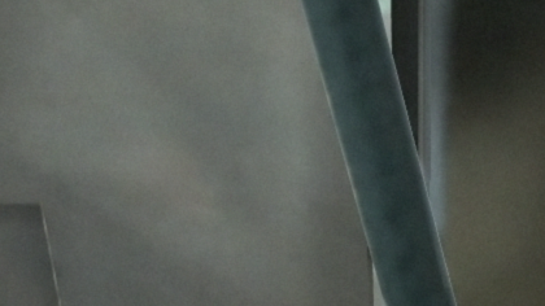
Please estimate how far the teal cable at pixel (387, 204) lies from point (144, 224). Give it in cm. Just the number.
21.3
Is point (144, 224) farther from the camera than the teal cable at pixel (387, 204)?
yep
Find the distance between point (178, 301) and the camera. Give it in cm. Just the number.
44.2
